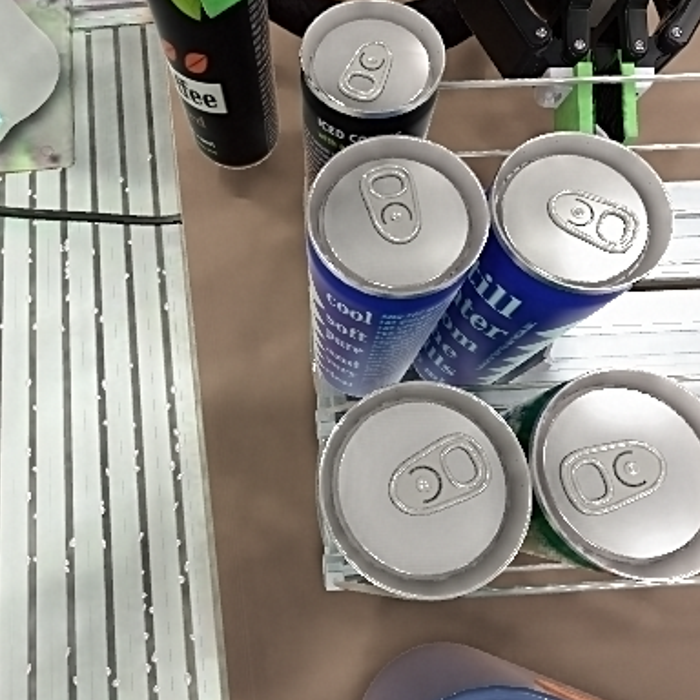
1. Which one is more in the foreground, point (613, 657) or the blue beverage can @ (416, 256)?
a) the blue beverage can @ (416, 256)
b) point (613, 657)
a)
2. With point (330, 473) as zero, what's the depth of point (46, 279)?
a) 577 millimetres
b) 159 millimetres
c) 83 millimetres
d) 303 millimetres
d)
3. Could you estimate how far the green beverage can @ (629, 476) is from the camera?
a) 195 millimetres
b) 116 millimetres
b)
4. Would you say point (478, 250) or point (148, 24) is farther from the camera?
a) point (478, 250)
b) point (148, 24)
b)
